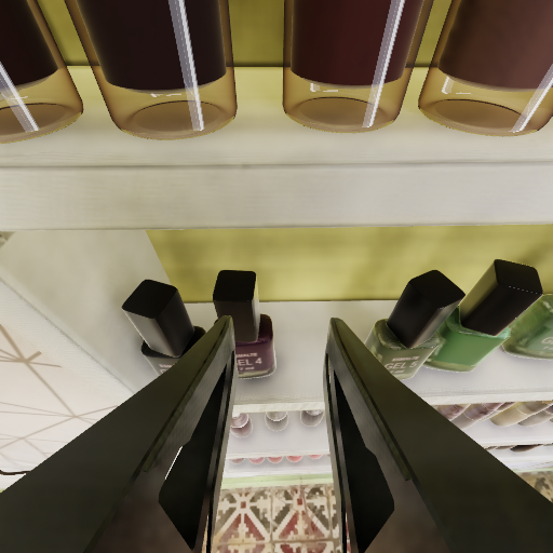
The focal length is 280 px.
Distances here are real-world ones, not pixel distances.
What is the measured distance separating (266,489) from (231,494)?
129mm

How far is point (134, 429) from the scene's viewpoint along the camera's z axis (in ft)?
0.16

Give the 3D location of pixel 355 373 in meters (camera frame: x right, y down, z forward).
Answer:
(0.019, 0.023, 0.065)

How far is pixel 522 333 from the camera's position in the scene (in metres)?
0.17

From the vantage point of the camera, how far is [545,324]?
0.513 feet

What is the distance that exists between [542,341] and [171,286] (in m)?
0.21

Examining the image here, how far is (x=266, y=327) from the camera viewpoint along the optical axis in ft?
0.48

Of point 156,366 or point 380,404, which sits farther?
point 156,366

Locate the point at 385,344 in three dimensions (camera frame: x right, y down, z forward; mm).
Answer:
(55, 34, 141)

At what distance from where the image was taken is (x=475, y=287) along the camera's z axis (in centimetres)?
14.0

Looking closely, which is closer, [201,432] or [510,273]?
[201,432]

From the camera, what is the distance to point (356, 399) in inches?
2.39

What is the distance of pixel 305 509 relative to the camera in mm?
1004

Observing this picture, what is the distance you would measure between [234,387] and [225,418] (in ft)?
0.04

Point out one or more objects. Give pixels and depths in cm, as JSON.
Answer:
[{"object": "square green bottle", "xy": [403, 327], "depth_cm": 13.4}]

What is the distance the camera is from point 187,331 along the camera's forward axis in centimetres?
13.8

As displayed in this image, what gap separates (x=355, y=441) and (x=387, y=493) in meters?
0.01

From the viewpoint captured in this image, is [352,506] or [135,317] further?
[135,317]
